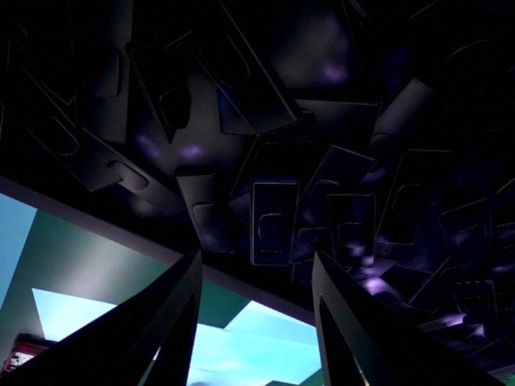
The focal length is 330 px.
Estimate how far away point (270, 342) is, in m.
0.28
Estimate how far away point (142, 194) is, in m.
0.12
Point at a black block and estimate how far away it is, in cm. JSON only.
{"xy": [284, 187], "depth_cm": 10.5}
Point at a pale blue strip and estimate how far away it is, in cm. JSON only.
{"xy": [265, 359], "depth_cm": 29.9}
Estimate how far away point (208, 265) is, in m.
0.14
